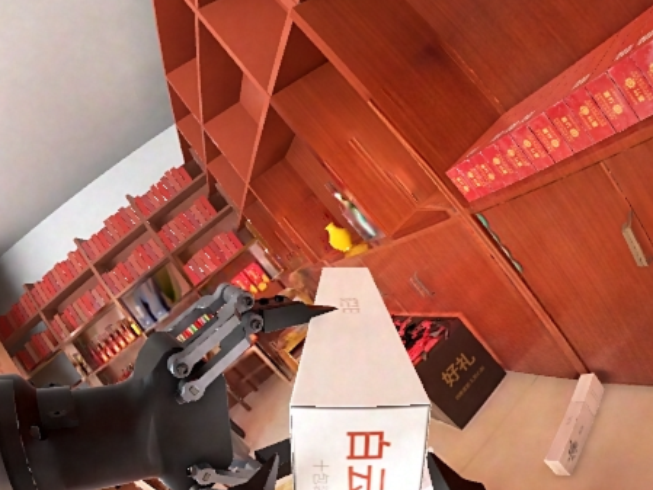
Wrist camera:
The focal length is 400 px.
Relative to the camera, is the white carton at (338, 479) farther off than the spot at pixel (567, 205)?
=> no
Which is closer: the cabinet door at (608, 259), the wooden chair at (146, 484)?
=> The cabinet door, it seems.
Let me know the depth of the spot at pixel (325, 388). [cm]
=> Estimated at 13.3 cm.
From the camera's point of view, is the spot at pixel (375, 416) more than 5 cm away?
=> yes
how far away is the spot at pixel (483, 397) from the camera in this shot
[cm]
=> Close to 132.7 cm.
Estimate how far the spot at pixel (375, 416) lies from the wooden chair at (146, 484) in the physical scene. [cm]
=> approx 204.4 cm
